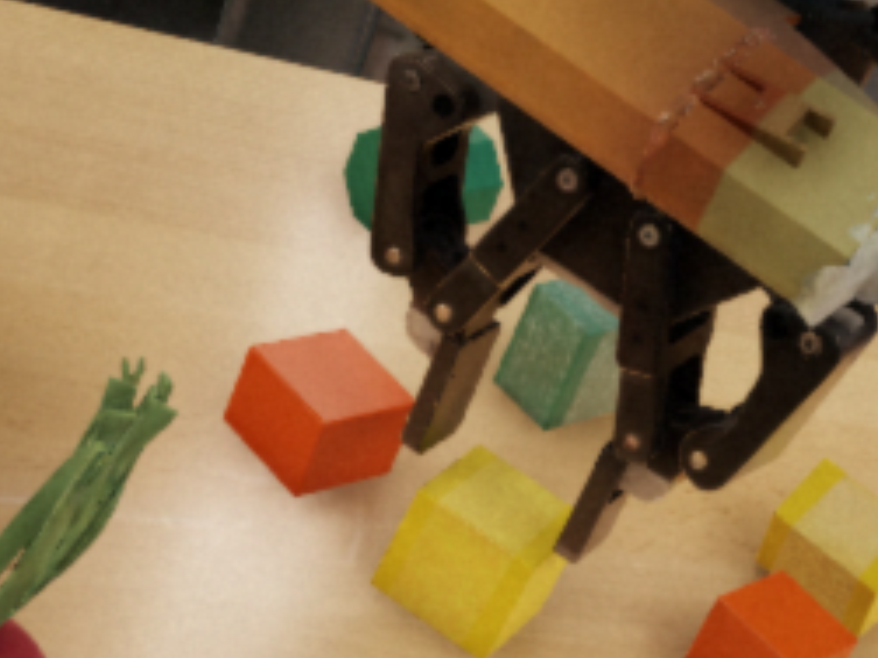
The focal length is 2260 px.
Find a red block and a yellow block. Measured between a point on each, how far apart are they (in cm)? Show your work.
Red block: pixel (295, 411), depth ≈ 62.5 cm
Yellow block: pixel (463, 565), depth ≈ 60.6 cm
Gap across the image ≈ 6.4 cm
Depth gap = 62.5 - 60.6 = 1.9 cm
Straight-line distance = sqrt(gap across the image^2 + depth gap^2) = sqrt(6.4^2 + 1.9^2) = 6.7 cm
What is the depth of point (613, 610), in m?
0.653
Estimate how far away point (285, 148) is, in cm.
77.5
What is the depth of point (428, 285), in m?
0.586
